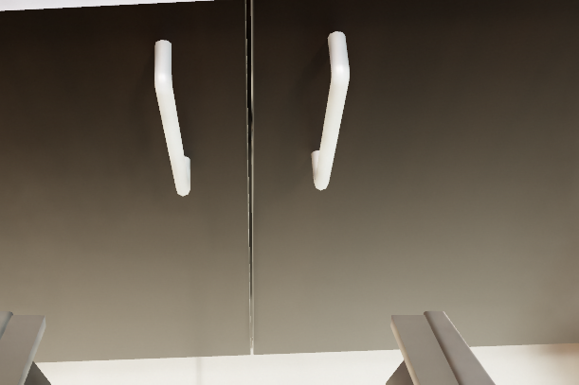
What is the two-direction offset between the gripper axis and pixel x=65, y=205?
In the tool frame, pointing the fingers straight at pixel x=65, y=205 calls for a shift of 11 cm to the left and 11 cm down.
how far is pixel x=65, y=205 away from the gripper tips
Estimated at 37 cm.
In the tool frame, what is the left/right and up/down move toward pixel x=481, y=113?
Go 15 cm to the right and 2 cm down.
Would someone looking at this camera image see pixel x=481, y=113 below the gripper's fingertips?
No.
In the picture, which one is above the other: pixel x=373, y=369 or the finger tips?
In the picture, the finger tips are above pixel x=373, y=369.
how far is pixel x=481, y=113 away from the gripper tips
Estimated at 31 cm.
